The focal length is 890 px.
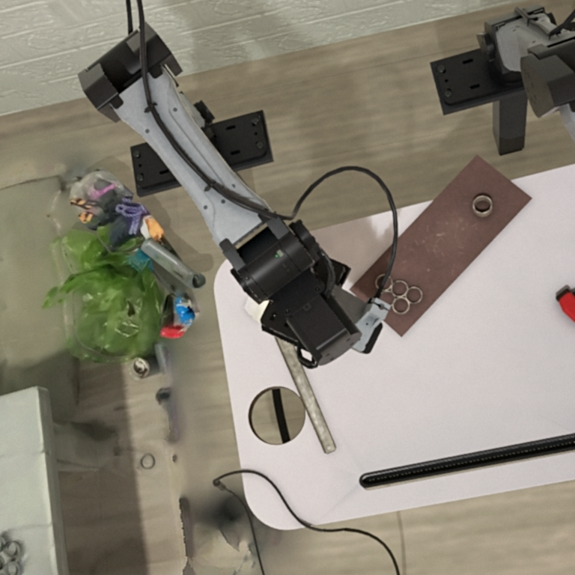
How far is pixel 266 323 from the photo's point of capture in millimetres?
1032

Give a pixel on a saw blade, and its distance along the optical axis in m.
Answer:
[305, 389], 1.198 m

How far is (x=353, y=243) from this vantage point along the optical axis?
1.235m

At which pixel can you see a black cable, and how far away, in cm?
(221, 486), 126.6 cm

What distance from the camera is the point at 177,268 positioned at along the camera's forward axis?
1.470 metres

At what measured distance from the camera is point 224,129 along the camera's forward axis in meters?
1.297

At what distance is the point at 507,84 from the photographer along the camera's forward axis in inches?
47.76

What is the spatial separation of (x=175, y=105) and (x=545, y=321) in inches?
22.77

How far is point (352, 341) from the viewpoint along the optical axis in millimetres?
927

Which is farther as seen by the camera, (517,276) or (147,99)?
(517,276)

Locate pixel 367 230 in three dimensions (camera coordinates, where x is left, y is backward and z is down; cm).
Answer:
(-11.2, -123.5, -7.9)

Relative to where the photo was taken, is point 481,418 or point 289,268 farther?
point 481,418

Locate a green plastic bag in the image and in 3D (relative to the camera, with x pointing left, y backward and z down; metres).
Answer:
(104, 306), at (0.312, -1.512, 0.033)

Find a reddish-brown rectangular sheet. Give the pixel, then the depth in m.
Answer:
(435,237), 1.208 m

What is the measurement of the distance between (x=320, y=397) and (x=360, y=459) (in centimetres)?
9.8

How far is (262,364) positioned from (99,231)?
1.555 ft

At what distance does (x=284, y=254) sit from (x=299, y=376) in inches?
15.01

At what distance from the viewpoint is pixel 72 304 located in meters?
1.558

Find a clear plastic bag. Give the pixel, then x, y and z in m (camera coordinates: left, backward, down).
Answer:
(88, 197), at (0.343, -1.531, -0.156)

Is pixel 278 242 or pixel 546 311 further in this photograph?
pixel 546 311

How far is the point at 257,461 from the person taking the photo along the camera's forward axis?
3.909ft

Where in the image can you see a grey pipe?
(183, 271)

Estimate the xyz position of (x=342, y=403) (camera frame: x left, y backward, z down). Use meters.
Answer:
(-0.074, -1.184, 0.156)
